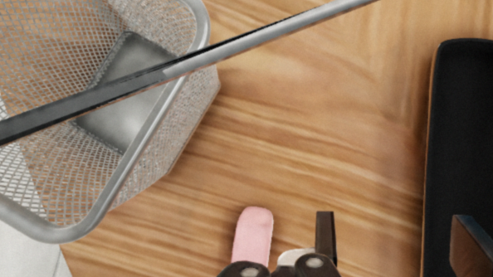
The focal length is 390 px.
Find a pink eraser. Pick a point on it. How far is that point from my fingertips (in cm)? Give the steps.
Where the fingertips would meet: at (389, 232), depth ≈ 16.2 cm
Pink eraser: at (245, 242), depth ≈ 22.4 cm
Forward = object depth - fingertip depth = 22.4 - 16.2 = 6.2 cm
Right of the fingertips ≈ -6.8 cm
Down from the fingertips ≈ 2.4 cm
Total distance = √(forward² + right² + down²) = √(6.2² + (-6.8)² + 2.4²) = 9.5 cm
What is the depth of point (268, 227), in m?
0.23
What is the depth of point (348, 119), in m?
0.24
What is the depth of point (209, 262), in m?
0.23
